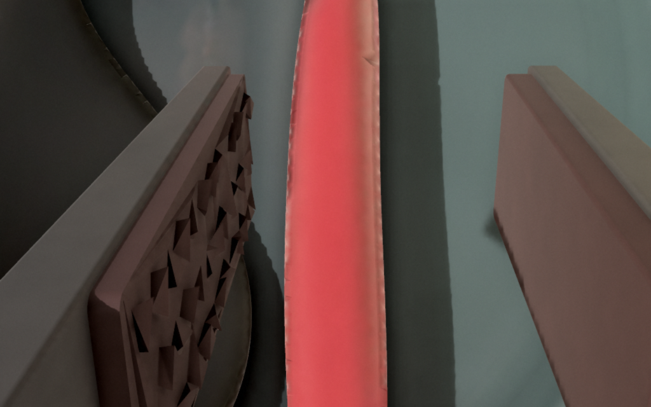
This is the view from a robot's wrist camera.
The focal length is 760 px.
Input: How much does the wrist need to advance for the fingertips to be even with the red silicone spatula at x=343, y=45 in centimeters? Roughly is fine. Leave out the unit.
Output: 5
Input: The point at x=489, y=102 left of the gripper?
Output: No
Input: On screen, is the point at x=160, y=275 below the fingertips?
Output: Yes
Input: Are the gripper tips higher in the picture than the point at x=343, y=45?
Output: No
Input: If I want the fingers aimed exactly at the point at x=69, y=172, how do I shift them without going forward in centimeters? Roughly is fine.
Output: left 6, then down 2
